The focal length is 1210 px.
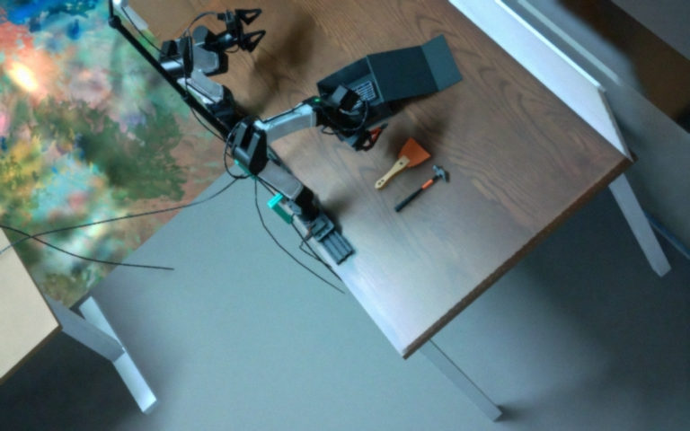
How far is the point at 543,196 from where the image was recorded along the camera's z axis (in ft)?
11.018

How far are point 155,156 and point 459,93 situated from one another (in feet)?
4.983

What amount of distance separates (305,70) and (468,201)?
2.700 feet

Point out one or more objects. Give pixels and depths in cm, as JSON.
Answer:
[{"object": "black hammer", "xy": [399, 206], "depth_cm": 353.3}, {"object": "orange scraper", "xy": [416, 154], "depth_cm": 359.3}]

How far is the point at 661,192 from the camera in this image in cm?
356.4

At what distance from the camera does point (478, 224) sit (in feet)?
11.178

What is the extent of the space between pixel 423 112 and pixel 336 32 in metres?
0.500

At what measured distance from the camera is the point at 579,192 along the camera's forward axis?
130.50 inches

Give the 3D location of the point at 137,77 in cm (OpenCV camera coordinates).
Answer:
(-76.0, -50.4, 441.0)

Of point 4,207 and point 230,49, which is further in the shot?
point 4,207

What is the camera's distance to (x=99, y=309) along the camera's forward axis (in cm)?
485.9

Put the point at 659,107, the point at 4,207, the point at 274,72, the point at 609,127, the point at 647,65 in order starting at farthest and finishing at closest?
the point at 4,207 > the point at 274,72 > the point at 609,127 > the point at 659,107 > the point at 647,65

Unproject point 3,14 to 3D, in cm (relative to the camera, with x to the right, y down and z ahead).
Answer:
(-112.2, -65.9, 395.9)

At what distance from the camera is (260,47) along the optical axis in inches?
161.42

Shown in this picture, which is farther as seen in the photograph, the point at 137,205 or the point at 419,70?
the point at 137,205

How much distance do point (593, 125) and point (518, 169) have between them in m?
0.241

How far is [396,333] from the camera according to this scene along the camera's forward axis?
3358mm

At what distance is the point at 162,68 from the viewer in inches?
131.46
